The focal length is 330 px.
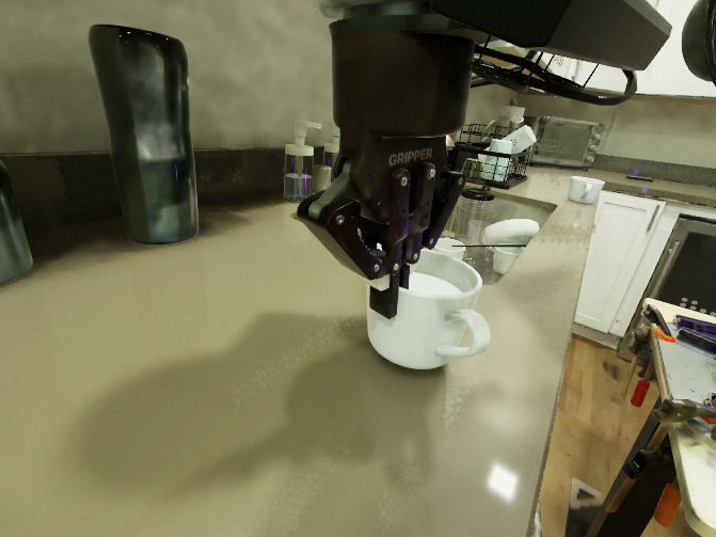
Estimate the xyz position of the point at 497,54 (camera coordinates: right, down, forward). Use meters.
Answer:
(0.070, -0.106, 0.154)

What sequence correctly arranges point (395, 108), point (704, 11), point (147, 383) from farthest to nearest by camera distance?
point (704, 11) → point (147, 383) → point (395, 108)

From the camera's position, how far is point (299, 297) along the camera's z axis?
0.371 m

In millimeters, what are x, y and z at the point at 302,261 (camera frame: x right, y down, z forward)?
(-73, -14, 455)

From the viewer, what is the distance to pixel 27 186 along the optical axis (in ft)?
1.453

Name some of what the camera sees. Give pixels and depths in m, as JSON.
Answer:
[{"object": "white mug", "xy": [422, 309], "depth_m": 0.230}, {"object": "black dish rack", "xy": [465, 148], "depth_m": 1.123}, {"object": "soap dispenser", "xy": [299, 175], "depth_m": 0.690}]

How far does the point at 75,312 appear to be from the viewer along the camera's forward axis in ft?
1.033

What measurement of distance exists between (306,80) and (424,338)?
0.746 m

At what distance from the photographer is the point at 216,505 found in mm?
185

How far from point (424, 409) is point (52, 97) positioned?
0.604 m

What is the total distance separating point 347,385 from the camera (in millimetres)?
264

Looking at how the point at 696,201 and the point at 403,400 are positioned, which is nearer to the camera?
the point at 403,400

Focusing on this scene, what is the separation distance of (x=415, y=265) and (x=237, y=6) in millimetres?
651

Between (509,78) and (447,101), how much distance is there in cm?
4.0

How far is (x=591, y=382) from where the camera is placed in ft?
5.397

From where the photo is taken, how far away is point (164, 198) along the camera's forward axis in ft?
1.416

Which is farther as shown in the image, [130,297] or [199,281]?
[199,281]

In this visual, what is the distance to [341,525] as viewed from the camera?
0.181 metres
